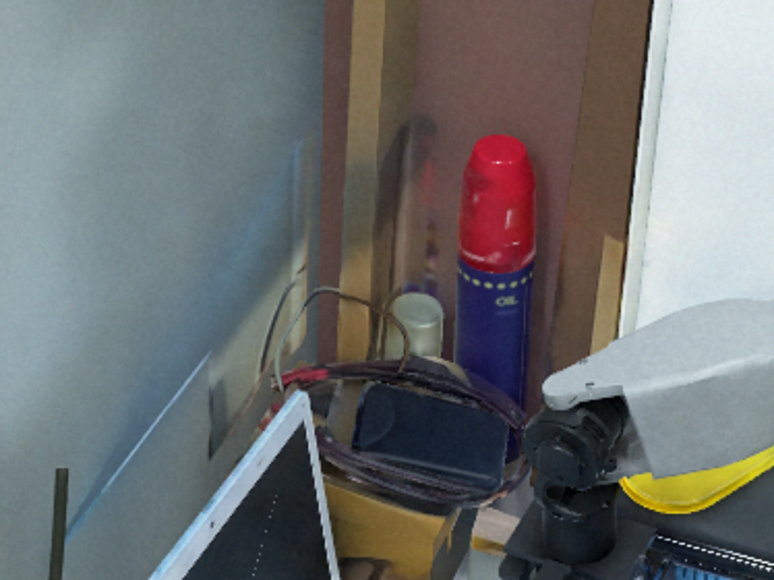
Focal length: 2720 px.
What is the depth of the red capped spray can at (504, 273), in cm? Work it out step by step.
Real size ~ 6.5 cm
Edge pixels: (457, 272), (533, 275)
Size in the image = sqrt((533 - 457)**2 + (275 - 272)**2) = 76 px
Depth = focal length * real size / size in the image = 2720 * 6.5 / 76 = 232.6 cm
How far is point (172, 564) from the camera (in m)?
2.00
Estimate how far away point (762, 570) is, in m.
2.17
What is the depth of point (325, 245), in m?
2.45
